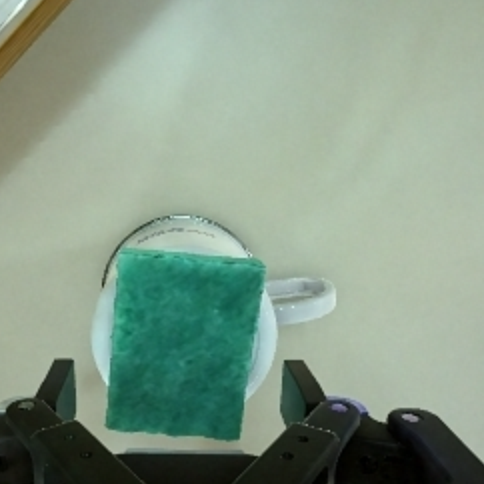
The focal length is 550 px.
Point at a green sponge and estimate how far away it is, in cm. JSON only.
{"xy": [163, 317], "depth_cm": 22.8}
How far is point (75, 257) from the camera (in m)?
0.33
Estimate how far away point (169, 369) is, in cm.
23.4
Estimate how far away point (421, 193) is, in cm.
31.8
